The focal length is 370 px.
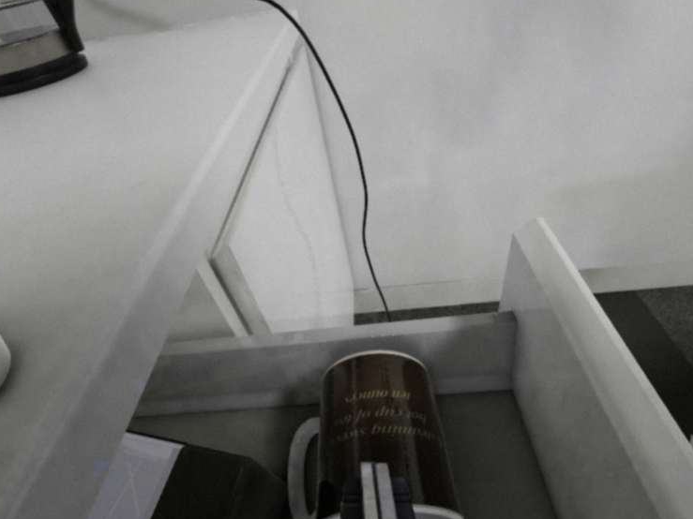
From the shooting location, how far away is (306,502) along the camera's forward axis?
0.904ft

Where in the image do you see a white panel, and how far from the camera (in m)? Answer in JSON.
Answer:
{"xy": [288, 287], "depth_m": 0.441}

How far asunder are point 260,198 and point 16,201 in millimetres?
184

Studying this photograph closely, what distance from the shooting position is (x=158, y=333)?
0.609 ft

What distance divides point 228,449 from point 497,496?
214 millimetres

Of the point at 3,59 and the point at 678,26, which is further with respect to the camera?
the point at 678,26

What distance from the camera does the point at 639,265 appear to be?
3.674 feet

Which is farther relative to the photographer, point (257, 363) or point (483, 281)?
point (483, 281)

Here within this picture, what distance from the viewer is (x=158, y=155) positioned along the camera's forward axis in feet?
0.921

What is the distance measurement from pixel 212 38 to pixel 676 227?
1.239m

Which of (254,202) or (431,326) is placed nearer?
(431,326)

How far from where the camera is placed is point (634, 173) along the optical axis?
2.991ft

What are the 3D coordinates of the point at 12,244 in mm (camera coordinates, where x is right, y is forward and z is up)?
(-194, 216, 9)

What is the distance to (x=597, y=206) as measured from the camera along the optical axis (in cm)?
97.9

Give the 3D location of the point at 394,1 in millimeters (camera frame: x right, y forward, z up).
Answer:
(87, 678, 472)

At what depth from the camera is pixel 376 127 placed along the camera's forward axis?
0.839m

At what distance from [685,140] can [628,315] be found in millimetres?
529

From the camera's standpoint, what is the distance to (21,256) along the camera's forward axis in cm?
20.5
